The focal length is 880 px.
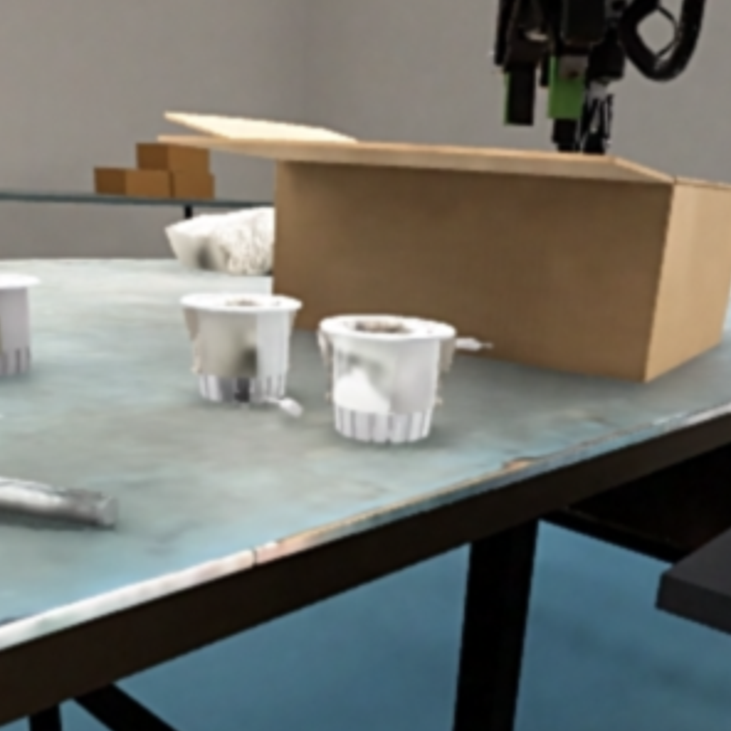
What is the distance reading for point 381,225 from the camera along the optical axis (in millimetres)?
703

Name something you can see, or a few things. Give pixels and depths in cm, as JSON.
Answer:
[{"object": "brown cardboard box", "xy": [512, 221], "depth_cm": 64.3}, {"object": "dark grey rod", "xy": [45, 497], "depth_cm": 30.4}]

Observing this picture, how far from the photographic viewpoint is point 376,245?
2.325ft

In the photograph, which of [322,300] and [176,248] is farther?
[176,248]

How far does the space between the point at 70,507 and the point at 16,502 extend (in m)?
0.020

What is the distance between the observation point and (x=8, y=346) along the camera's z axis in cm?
52.9

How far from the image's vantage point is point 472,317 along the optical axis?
672mm

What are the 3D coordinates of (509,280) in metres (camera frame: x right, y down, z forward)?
(0.104, -0.058, 0.651)

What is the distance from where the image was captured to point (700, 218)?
67.2 cm

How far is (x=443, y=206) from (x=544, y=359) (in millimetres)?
135

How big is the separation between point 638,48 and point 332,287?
470 mm

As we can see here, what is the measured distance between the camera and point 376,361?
417 millimetres

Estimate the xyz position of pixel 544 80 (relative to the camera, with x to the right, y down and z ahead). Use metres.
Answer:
(0.201, -0.310, 1.050)

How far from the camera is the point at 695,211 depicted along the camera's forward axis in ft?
2.148

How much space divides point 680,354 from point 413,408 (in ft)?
1.132

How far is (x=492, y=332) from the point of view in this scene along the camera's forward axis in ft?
2.183
